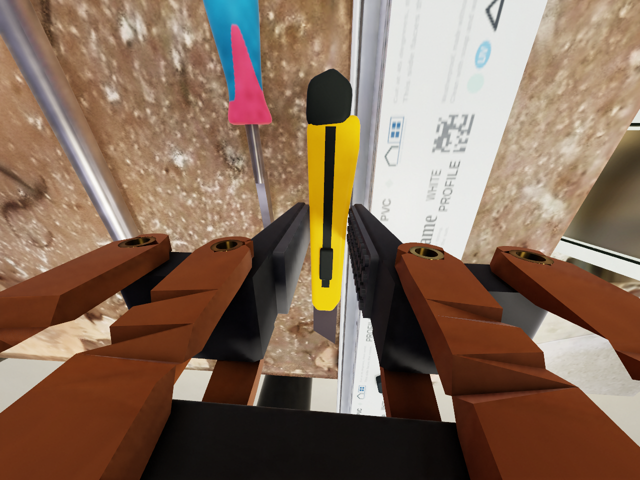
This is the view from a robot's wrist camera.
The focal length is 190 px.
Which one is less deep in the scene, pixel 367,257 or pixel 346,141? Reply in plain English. That's pixel 367,257.
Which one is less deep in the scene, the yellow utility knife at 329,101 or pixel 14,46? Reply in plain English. That's the yellow utility knife at 329,101.
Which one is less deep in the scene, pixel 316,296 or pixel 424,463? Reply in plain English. That's pixel 424,463.
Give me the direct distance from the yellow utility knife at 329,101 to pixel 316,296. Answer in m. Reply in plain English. Best guess: 0.103 meters.
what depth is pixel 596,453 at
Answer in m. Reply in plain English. Roughly 0.012 meters.
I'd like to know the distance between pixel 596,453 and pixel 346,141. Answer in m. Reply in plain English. approx 0.097 meters
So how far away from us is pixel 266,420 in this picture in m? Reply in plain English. Approximately 0.017 meters.
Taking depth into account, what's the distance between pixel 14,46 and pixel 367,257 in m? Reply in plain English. Around 0.237 meters.
